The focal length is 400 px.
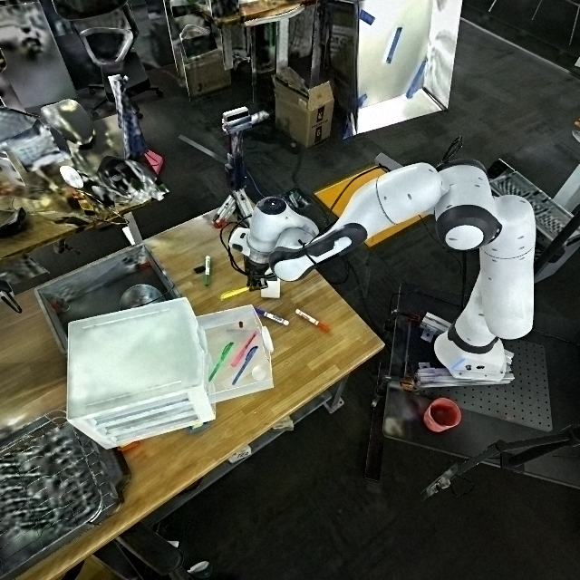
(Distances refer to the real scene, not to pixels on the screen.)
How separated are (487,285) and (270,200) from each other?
55.8 centimetres

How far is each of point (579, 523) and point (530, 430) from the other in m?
0.972

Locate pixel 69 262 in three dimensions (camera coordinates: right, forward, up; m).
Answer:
(-1.366, 2.481, 0.171)

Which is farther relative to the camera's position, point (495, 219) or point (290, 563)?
point (290, 563)

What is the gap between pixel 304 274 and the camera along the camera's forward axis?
95.7cm

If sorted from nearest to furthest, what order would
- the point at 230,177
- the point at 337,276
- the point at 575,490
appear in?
the point at 230,177 < the point at 575,490 < the point at 337,276

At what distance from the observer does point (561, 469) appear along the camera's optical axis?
1.170 meters

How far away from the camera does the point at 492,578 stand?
5.402 feet

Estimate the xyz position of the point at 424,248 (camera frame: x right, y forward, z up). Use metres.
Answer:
(0.893, 2.659, 0.274)

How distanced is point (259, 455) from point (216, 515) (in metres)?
0.304

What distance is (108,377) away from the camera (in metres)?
0.974

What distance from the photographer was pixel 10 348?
132.8 centimetres

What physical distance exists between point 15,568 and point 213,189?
241.9 cm

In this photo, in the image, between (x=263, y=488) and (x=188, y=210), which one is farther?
(x=188, y=210)

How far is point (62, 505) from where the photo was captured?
105.6cm

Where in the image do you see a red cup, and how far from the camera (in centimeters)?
[445, 412], 122.8 centimeters

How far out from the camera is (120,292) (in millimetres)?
1468

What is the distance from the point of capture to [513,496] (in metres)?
1.826
